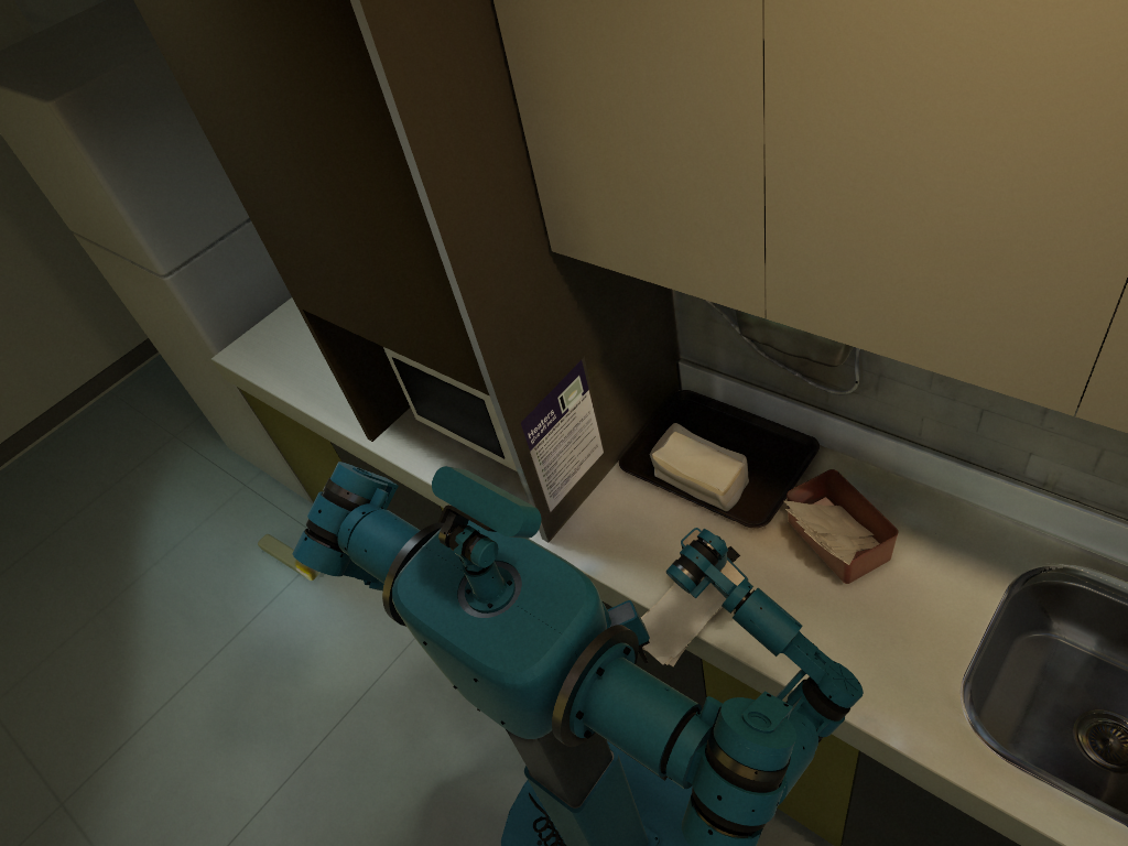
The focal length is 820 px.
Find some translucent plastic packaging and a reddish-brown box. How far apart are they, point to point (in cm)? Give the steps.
Translucent plastic packaging: at (684, 486), depth ~ 191.1 cm
Reddish-brown box: at (868, 514), depth ~ 173.0 cm
Gap in the image plane ~ 36.5 cm
Depth gap = 191.1 - 173.0 = 18.1 cm
Total distance = sqrt(gap in the image plane**2 + depth gap**2) = sqrt(36.5**2 + 18.1**2) = 40.7 cm
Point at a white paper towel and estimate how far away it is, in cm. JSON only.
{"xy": [843, 529], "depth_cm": 171.5}
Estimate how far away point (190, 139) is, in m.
2.43
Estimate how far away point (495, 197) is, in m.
1.36
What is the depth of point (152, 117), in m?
2.32
